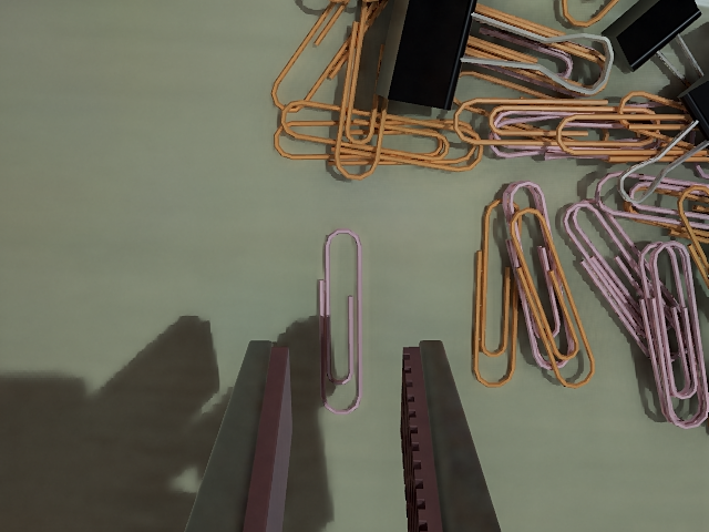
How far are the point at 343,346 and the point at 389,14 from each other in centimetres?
7.9

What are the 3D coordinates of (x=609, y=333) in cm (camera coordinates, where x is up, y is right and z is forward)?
(-1.7, 6.3, 20.8)

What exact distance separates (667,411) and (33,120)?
0.17 m

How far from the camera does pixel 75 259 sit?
20.3 cm

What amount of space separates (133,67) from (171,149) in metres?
0.02

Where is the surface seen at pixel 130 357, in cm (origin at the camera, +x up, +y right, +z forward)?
(-2.3, -5.6, 20.9)

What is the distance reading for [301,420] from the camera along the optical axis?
21.3 centimetres

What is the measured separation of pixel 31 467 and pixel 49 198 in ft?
0.23

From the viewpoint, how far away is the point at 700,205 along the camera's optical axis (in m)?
0.20

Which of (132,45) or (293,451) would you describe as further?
(293,451)

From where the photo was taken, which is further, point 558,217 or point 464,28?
point 558,217

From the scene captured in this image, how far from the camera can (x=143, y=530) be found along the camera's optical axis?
0.22 meters

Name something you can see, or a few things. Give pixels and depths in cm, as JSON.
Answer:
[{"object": "orange paper clip", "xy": [502, 349], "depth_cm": 20.7}, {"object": "black binder clip", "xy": [698, 111], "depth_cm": 18.4}, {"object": "pink paper clip", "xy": [325, 285], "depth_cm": 20.4}]

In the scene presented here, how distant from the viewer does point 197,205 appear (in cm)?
20.1

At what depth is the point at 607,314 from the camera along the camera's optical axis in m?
0.21

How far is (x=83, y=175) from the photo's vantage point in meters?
0.20

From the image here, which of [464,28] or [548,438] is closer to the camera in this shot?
[464,28]

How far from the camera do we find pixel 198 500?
11.7cm
